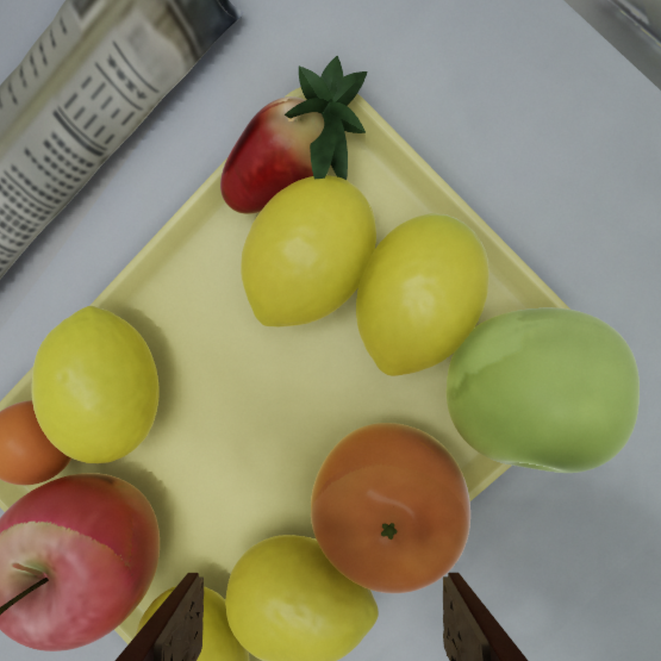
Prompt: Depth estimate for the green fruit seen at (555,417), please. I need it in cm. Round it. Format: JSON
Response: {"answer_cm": 18}

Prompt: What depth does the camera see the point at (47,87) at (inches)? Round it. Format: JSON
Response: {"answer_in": 10}

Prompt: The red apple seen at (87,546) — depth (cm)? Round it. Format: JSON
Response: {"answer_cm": 22}

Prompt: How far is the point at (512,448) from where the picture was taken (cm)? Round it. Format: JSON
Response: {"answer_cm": 19}

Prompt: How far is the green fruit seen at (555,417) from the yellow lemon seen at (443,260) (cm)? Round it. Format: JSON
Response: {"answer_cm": 8}

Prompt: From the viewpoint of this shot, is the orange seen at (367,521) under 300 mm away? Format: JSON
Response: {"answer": true}

